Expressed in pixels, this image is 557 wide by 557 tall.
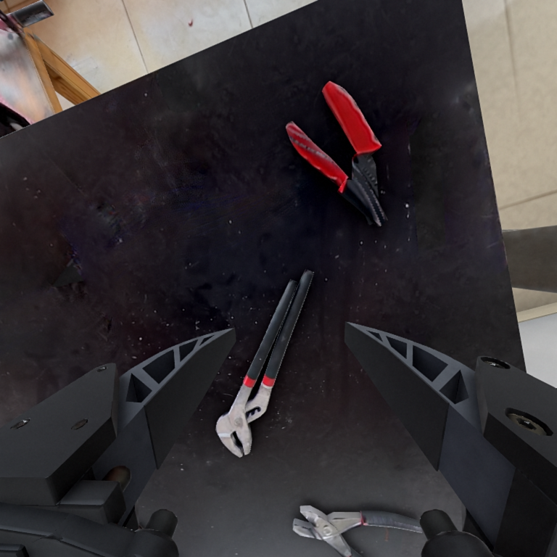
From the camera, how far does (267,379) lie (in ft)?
0.641

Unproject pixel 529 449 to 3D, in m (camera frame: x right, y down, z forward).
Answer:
(0.049, 0.033, 0.032)

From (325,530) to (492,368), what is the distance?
0.344 metres

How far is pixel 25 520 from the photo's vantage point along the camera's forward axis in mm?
31

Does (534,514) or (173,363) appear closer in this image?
(534,514)

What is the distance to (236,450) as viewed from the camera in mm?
213

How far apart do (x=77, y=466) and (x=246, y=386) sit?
189 millimetres

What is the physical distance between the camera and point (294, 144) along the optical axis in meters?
0.167

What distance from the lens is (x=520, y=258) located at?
0.275 m

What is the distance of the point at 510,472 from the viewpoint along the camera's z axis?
3.6 cm

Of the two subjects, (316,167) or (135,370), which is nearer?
(135,370)

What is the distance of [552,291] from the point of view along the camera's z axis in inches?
9.62

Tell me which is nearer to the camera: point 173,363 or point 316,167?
point 173,363

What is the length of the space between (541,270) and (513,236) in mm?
67

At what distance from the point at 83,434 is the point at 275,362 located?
17.0cm

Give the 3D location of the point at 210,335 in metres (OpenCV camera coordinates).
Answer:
(-0.043, 0.036, 0.105)

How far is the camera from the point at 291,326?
0.611 feet

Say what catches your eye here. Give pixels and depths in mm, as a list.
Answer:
- water pump pliers [239, 418]: 206 mm
- red handled wire stripper [362, 170]: 167 mm
- slip joint pliers [338, 522]: 217 mm
